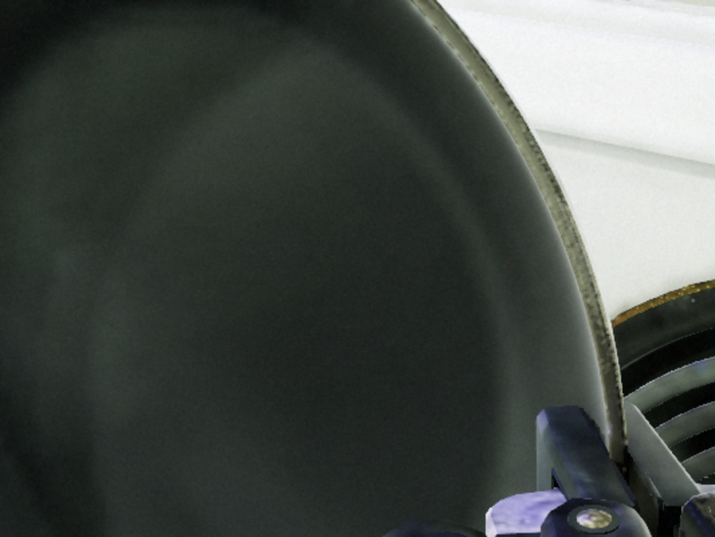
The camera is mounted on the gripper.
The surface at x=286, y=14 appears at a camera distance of 7 in.
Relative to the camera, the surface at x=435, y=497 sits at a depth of 8 in.
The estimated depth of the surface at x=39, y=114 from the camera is 9 in.
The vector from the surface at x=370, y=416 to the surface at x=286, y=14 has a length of 3 in.
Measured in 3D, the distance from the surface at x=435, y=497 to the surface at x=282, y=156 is 3 in.
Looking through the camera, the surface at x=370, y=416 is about 8 in away.
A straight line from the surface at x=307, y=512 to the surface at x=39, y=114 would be 4 in long.
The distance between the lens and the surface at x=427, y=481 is 8 in.
